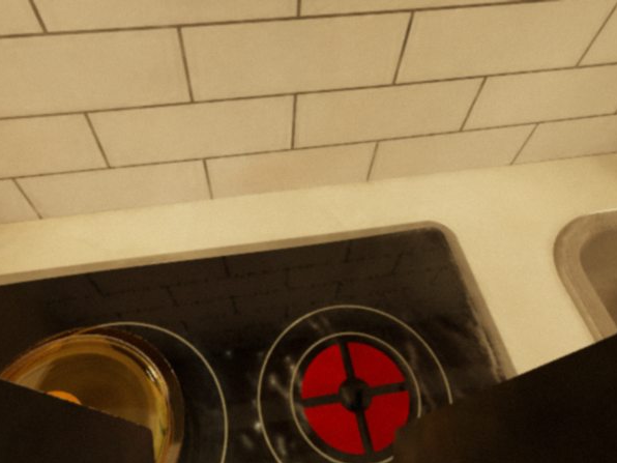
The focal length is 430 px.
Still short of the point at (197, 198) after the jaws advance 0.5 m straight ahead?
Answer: nope
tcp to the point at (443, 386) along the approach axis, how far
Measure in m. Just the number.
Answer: 0.110
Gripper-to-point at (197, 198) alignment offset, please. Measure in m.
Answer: 0.054 to the left, 0.026 up
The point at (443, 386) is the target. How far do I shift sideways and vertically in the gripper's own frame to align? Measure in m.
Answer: 0.076 to the right, 0.054 down
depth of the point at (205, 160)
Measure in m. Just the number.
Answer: 0.236
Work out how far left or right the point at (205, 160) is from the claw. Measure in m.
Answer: 0.044 to the left
